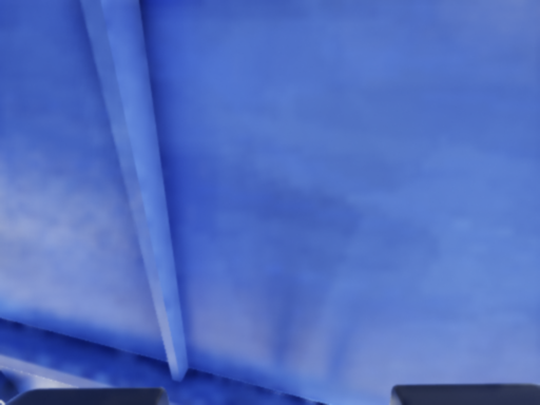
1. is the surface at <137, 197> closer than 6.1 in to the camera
yes
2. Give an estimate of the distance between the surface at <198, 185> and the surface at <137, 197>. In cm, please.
It's about 1.3 cm.
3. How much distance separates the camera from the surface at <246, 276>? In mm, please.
I'd estimate 95 mm.
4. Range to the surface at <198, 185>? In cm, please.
7.9 cm, roughly.
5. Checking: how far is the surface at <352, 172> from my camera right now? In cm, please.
Roughly 6.9 cm from the viewpoint.
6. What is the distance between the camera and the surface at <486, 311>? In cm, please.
It's about 8.4 cm away.
